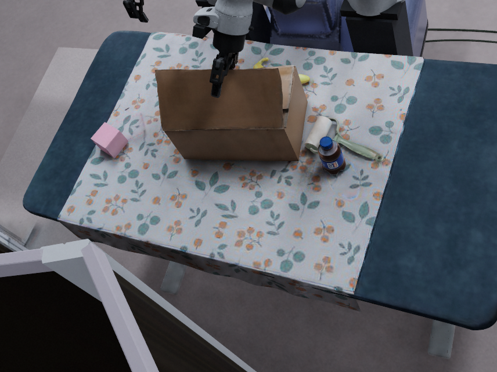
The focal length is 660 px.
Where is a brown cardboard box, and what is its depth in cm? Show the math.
Location: (248, 104)
Edges: (160, 117), (305, 112)
Size in pixels = sqrt((305 - 160)^2 + (117 - 112)^2) = 145 px
Real size ≈ 39.8 cm
Distance = focal length * real size / size in pixels = 660 * 39.8 / 145 = 181.2 cm
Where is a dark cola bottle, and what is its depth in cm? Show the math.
Location: (329, 160)
Edges: (321, 161), (342, 154)
Size in pixels = sqrt((342 - 321)^2 + (161 - 154)^2) = 22 px
Real size ≈ 5.6 cm
Distance = focal length * real size / size in pixels = 660 * 5.6 / 22 = 168.0 cm
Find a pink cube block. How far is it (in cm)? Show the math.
Location: (105, 134)
Edges: (97, 129), (121, 149)
Size in pixels = sqrt((121 - 97)^2 + (149 - 129)^2) = 31 px
Real size ≈ 9.3 cm
Distance = focal length * real size / size in pixels = 660 * 9.3 / 31 = 198.0 cm
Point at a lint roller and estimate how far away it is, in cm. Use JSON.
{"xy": [314, 134], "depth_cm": 175.3}
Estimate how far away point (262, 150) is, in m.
1.763
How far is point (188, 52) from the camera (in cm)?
211.1
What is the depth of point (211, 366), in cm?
84.0
